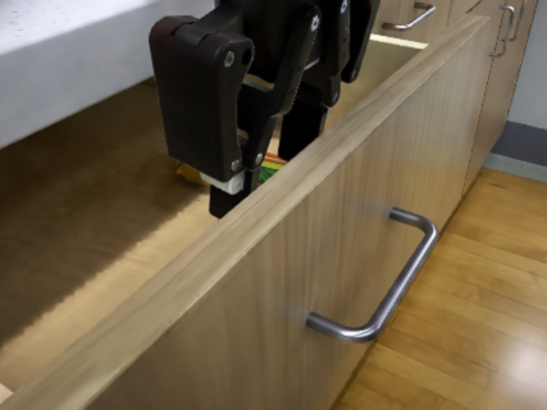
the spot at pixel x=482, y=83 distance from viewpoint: 123.8 centimetres
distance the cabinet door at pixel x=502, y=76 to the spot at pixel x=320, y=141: 136.4 centimetres
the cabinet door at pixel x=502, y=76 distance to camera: 144.3 centimetres
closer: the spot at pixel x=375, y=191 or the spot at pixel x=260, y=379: the spot at pixel x=260, y=379
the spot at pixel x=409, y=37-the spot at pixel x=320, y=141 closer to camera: the spot at pixel x=320, y=141
